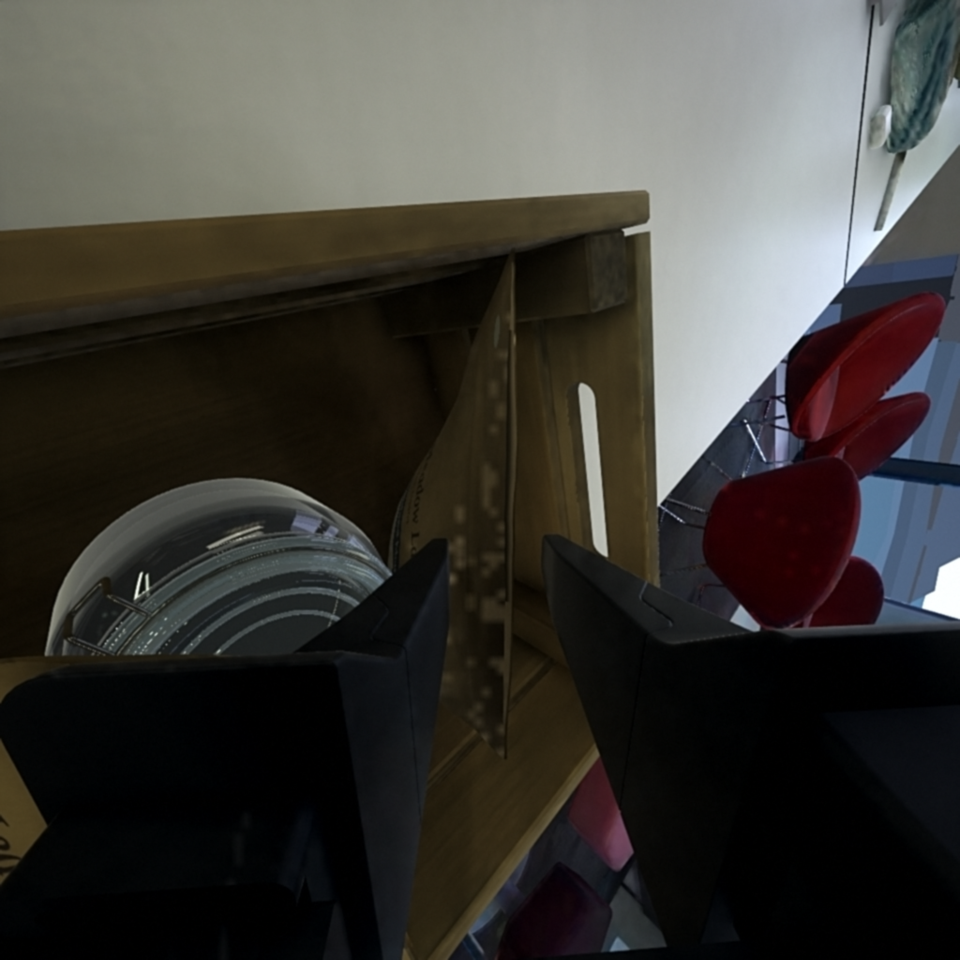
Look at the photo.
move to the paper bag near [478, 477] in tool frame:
left by 0.1in; up by 0.7in; forward by 0.6in
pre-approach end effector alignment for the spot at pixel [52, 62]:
left by 5.5in; up by 5.4in
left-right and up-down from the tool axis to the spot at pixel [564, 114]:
right by 2.7in; up by 7.5in
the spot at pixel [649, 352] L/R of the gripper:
right
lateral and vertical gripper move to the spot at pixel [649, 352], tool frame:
right by 2.4in; up by 1.9in
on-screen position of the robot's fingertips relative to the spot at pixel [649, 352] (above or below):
below
